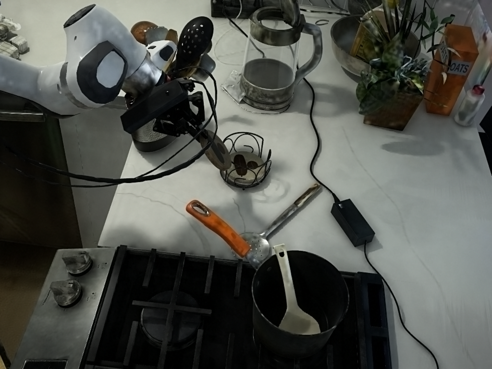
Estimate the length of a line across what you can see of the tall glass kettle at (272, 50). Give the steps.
Real span ≈ 21.0 cm
Opposite edges: (246, 47), (321, 58)
Apparent span = sqrt((321 - 246)^2 + (58 - 47)^2) = 76 px
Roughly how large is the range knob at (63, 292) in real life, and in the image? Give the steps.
Real span ≈ 5.1 cm
Opposite edges: (53, 294), (80, 290)
Apparent span = sqrt((80 - 53)^2 + (294 - 290)^2) = 27 px
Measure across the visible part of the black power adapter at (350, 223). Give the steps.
Real span ≈ 5.4 cm
Opposite edges: (342, 229), (362, 215)
Apparent span = sqrt((362 - 342)^2 + (229 - 215)^2) = 24 px
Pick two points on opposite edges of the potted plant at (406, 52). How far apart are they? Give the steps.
Real span ≈ 30.0 cm
Opposite edges: (405, 1), (409, 119)
Apparent span = sqrt((409 - 405)^2 + (119 - 1)^2) = 118 px
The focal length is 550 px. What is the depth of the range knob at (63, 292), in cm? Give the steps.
Distance = focal length * real span / apparent span = 550 * 5.1 / 27 = 103.9 cm
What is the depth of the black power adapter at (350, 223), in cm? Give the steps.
Distance = focal length * real span / apparent span = 550 * 5.4 / 24 = 123.8 cm
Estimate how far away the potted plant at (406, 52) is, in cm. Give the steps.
Distance = focal length * real span / apparent span = 550 * 30.0 / 118 = 139.8 cm
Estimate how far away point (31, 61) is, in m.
1.568
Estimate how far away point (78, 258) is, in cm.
109.1
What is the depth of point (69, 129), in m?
1.630
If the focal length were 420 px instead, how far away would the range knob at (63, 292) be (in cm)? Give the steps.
Distance = focal length * real span / apparent span = 420 * 5.1 / 27 = 79.3 cm
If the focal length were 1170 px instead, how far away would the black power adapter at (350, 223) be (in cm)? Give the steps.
Distance = focal length * real span / apparent span = 1170 * 5.4 / 24 = 263.2 cm
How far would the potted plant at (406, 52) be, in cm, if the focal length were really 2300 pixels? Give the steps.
Distance = focal length * real span / apparent span = 2300 * 30.0 / 118 = 584.7 cm
